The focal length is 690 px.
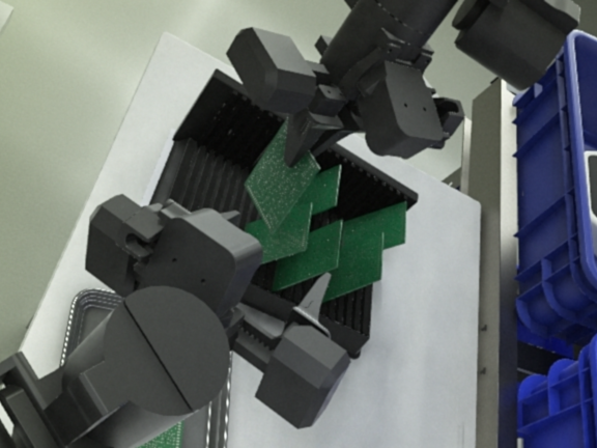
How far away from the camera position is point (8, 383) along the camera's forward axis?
31.7cm

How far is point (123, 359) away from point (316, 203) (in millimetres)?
436

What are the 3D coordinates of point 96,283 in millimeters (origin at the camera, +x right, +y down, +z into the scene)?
(-180, 53, 620)

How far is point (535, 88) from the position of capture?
970mm

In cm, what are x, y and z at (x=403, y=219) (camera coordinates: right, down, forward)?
(11.3, -0.5, 73.0)

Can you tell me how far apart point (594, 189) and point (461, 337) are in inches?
12.47

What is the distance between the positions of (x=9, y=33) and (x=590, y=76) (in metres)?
1.38

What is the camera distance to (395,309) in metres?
0.79

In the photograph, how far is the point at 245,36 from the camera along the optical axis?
1.511 feet

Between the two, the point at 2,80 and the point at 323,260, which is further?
the point at 2,80

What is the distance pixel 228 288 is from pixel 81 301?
0.28 metres

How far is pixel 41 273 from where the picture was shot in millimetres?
1490

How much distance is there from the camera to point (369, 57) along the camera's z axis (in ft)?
1.53

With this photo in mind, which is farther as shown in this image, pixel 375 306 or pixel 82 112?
pixel 82 112

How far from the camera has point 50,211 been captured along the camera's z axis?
1563 mm

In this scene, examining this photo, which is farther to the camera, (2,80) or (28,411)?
(2,80)

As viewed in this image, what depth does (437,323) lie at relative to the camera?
81.0cm
